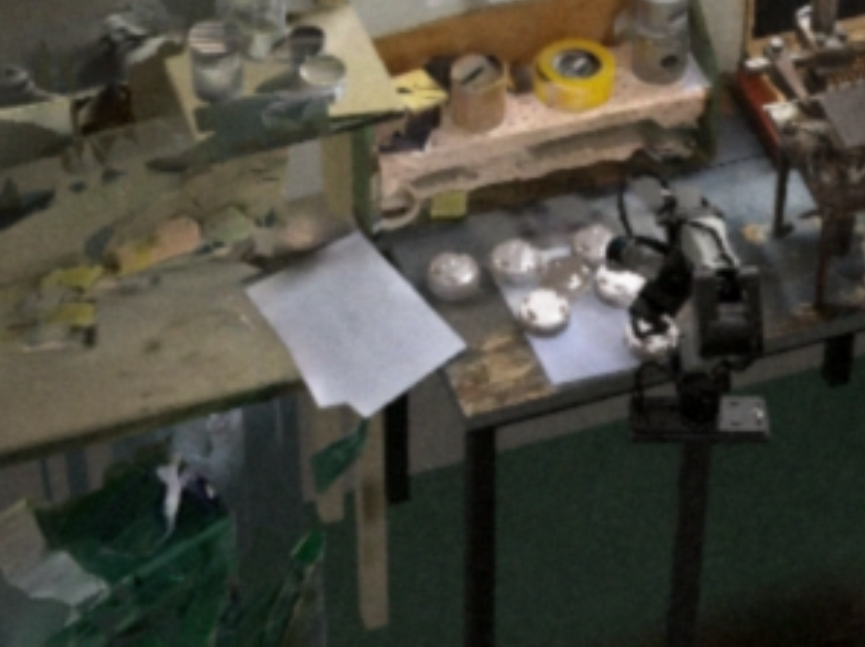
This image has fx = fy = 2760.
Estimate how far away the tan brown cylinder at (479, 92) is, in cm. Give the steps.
Real span ≈ 13.3 cm
Edges: (479, 52), (479, 133)
Span in pixels = 133 − 52 = 81 px
Distance from the camera = focal length × real span / span in pixels = 2760 × 13.3 / 81 = 453.2 cm
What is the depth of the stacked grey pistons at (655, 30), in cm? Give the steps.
Real span ≈ 9.3 cm
Edges: (632, 30), (689, 30)
Span in pixels = 689 − 632 = 57 px
Distance from the camera = focal length × real span / span in pixels = 2760 × 9.3 / 57 = 450.3 cm
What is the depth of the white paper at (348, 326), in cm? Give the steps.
Real span ≈ 23.4 cm
Edges: (294, 362), (410, 287)
Span in pixels = √((410 − 294)² + (362 − 287)²) = 138 px
Distance from the camera = focal length × real span / span in pixels = 2760 × 23.4 / 138 = 468.0 cm
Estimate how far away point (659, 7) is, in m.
4.462
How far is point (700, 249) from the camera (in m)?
3.969
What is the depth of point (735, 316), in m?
3.881
